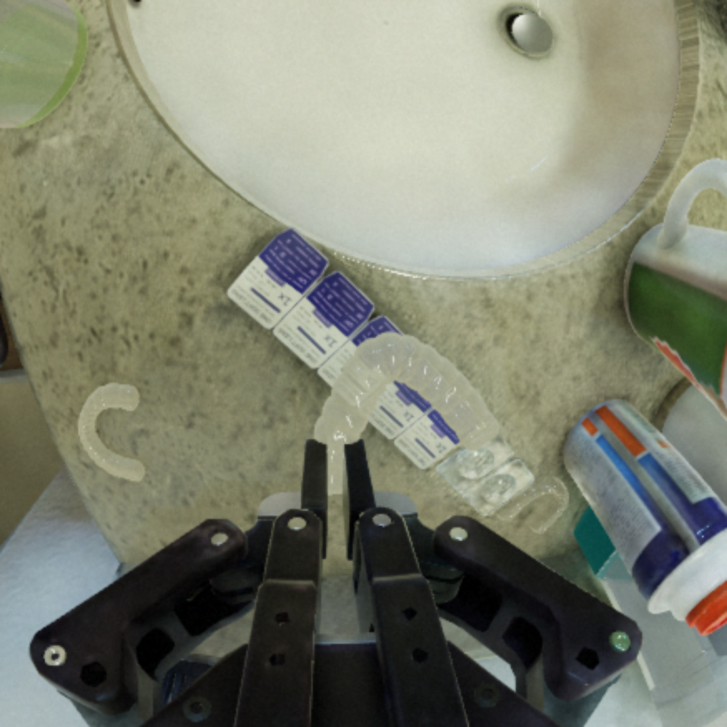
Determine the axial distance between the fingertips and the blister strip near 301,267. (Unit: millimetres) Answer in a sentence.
The fingertips would come level with the blister strip near 301,267 after a forward move of 67 millimeters.
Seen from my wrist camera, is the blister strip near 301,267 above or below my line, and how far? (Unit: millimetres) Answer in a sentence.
To line the gripper up with the blister strip near 301,267 in its own frame, it must move 58 millimeters up.
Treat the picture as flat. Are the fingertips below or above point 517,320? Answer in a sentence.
In the picture, the fingertips are below point 517,320.
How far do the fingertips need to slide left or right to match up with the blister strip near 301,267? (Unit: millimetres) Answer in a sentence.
The side-to-side move that centers the gripper on the blister strip near 301,267 is 13 millimeters left.
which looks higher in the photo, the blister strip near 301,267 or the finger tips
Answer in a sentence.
The blister strip near 301,267 is higher in the photo.
